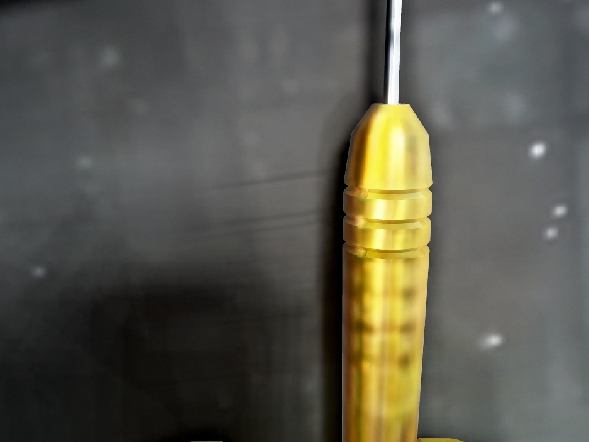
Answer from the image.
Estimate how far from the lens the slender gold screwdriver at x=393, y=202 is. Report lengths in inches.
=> Its depth is about 3 inches.
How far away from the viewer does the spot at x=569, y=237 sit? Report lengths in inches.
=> About 3 inches from the camera.
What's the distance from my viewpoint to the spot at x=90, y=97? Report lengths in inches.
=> Somewhere near 3 inches.
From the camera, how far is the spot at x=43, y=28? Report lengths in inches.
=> The depth is 3 inches.
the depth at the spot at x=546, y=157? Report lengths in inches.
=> The spot at x=546, y=157 sits about 3 inches away.
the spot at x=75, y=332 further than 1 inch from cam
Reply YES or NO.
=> YES
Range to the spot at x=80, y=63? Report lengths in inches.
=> About 3 inches.
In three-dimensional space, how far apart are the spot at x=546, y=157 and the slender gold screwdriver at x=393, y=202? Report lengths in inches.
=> Around 1 inch.
